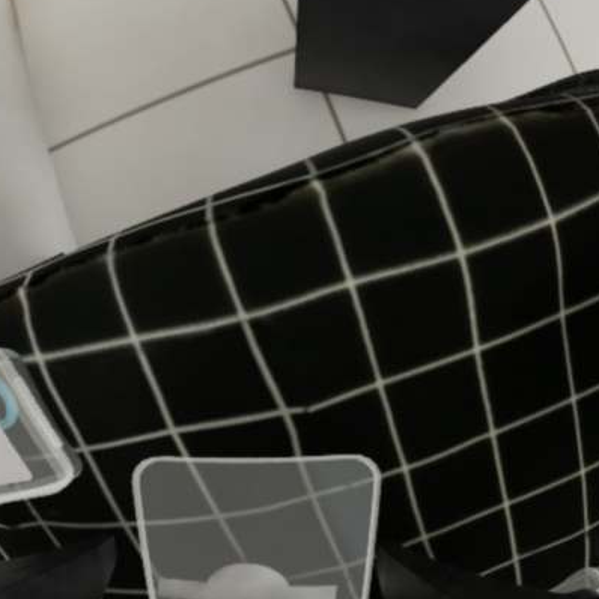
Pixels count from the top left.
Point (519, 479) and the clear flat lid @ (215, 551) are 11 cm apart.
By my estimate, the clear flat lid @ (215, 551) is 16 cm from the camera.
The depth of point (354, 51) is 36 cm.
Measured from the camera, point (231, 261) is 14 cm away.
The distance separating point (337, 369) and point (231, 261) is roughly 5 cm.
The camera sees point (337, 369) at a depth of 15 cm.
The scene depth at point (529, 285) is 14 cm.
